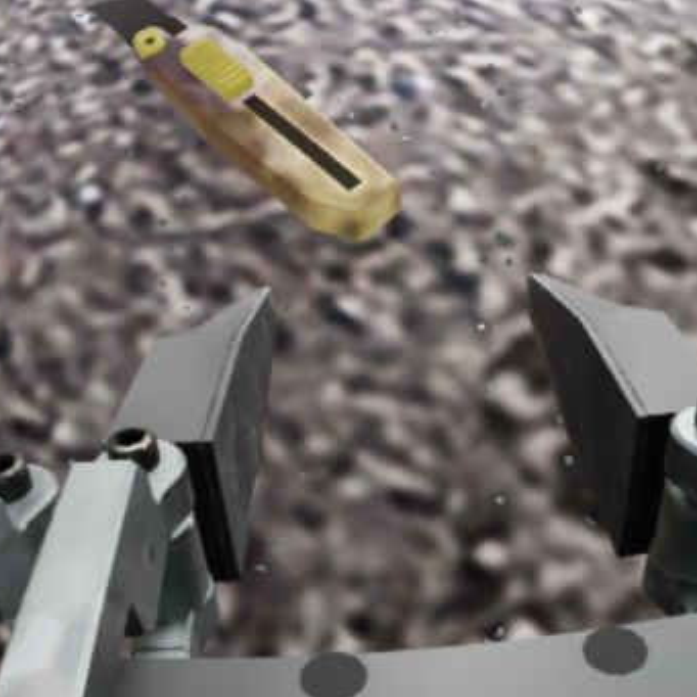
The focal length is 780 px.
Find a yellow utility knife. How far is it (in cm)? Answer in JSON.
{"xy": [350, 178], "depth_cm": 19.1}
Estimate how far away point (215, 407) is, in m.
0.086
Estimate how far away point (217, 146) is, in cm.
21.1
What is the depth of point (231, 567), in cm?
8.7
